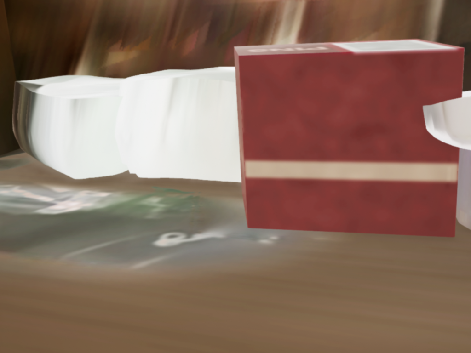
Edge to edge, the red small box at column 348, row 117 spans 63 millimetres.
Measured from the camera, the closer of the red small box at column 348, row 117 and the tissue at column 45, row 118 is the red small box.
